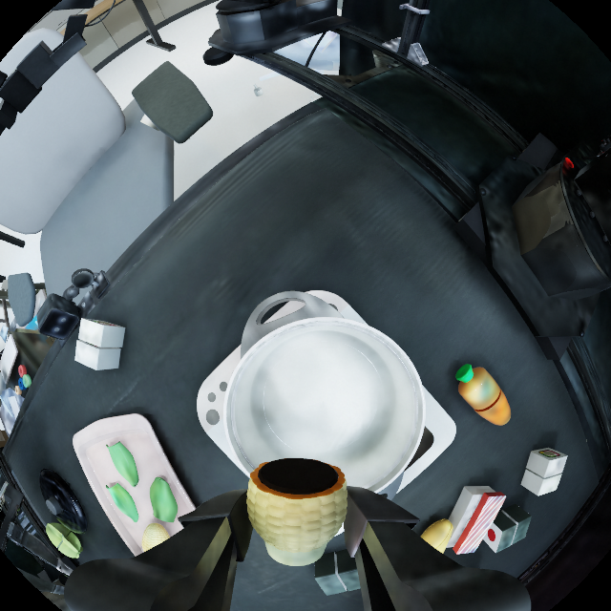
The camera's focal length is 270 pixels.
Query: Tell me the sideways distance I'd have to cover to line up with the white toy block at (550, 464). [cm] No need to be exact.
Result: 26 right
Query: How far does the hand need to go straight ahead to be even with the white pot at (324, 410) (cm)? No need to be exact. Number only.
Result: 10
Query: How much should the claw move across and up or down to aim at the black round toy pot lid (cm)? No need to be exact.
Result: 33 left; 19 down
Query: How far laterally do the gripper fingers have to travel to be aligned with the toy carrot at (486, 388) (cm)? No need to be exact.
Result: 16 right
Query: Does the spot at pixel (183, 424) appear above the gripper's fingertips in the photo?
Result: yes
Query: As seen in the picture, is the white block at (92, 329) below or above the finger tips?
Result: above
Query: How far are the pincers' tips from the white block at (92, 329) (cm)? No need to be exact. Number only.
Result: 24
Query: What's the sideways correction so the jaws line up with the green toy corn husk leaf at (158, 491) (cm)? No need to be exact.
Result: 15 left
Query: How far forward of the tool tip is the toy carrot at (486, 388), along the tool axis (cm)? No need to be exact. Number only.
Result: 10
